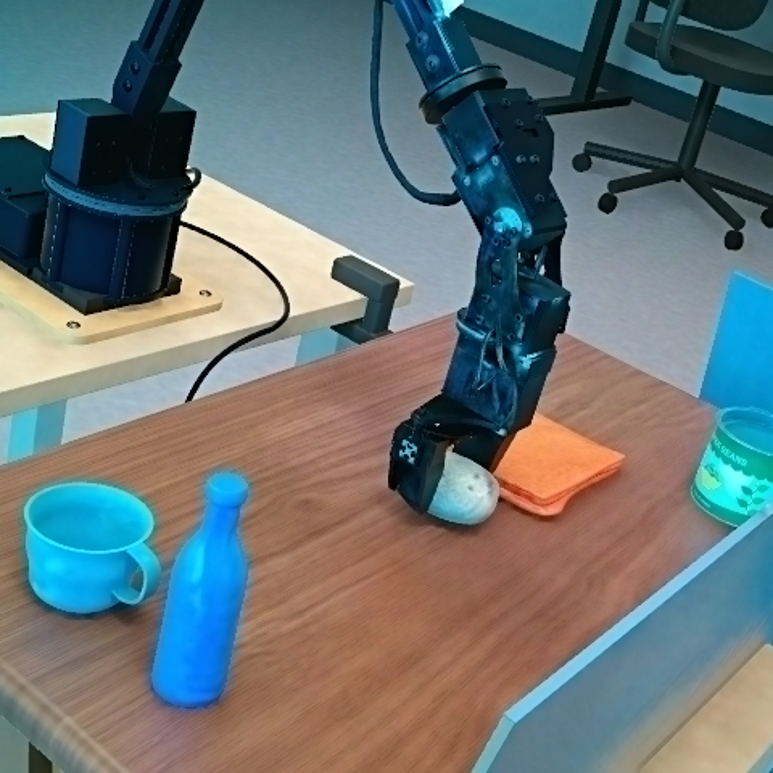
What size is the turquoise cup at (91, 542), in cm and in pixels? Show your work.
Physical size ≈ 6.4 cm
Edges: (85, 483), (99, 611)
Size in the image = √((99 - 85)² + (611 - 483)²) = 129 px
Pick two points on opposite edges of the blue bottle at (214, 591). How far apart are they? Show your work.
Physical size ≈ 3.2 cm
Edges: (169, 582), (244, 597)
Size in the image = √((244 - 169)² + (597 - 582)²) = 76 px
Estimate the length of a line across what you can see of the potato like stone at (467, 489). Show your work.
Physical size ≈ 3.5 cm
Edges: (457, 521), (475, 464)
Size in the image = √((475 - 457)² + (521 - 464)²) = 60 px
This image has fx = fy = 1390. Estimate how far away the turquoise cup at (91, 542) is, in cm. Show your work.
Depth = focal length · physical size / size in the image = 1390 · 6.4 / 129 = 69.0 cm
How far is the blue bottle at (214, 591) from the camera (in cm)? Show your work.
Depth = focal length · physical size / size in the image = 1390 · 3.2 / 76 = 58.5 cm
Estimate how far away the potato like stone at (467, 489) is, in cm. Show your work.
Depth = focal length · physical size / size in the image = 1390 · 3.5 / 60 = 81.1 cm
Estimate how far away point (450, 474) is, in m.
0.779
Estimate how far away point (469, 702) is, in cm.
65.4
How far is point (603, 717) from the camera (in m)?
0.513
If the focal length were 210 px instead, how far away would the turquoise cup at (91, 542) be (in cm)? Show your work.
Depth = focal length · physical size / size in the image = 210 · 6.4 / 129 = 10.4 cm
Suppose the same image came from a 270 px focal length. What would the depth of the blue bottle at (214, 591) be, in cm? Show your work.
Depth = focal length · physical size / size in the image = 270 · 3.2 / 76 = 11.4 cm
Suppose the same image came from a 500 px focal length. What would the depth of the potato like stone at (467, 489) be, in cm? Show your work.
Depth = focal length · physical size / size in the image = 500 · 3.5 / 60 = 29.2 cm
